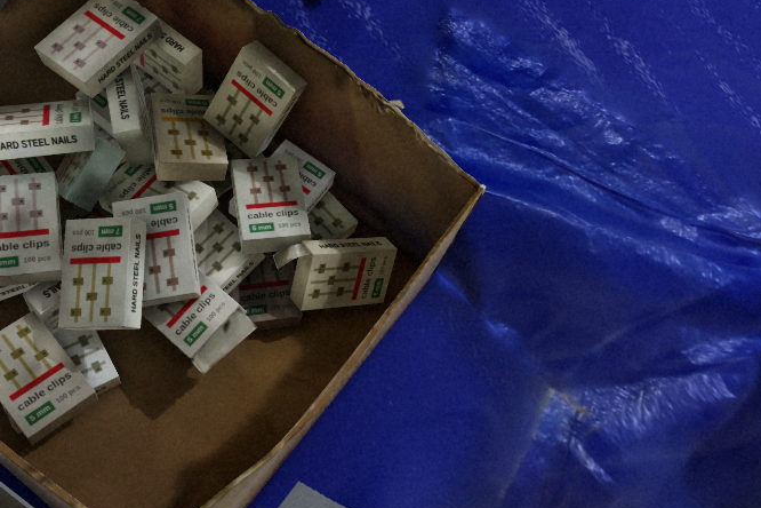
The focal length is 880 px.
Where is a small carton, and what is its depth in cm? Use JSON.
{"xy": [215, 336], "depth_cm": 76.7}
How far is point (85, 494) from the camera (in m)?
0.746
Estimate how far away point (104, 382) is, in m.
0.766
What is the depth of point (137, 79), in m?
0.840
